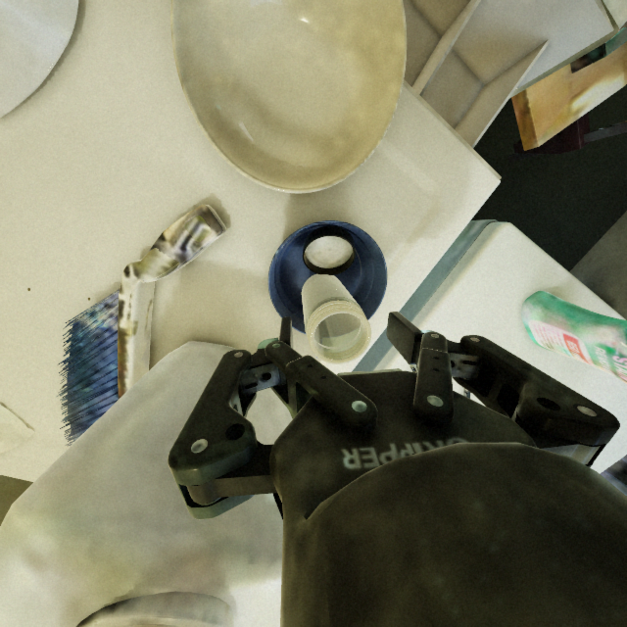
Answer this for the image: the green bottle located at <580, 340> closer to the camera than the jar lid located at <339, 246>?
no
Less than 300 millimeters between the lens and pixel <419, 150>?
yes
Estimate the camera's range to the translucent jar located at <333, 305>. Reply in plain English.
It's roughly 153 millimeters from the lens.
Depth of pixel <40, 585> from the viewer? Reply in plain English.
Looks like 93 millimeters.
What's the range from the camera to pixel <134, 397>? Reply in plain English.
Depth: 159 millimeters.
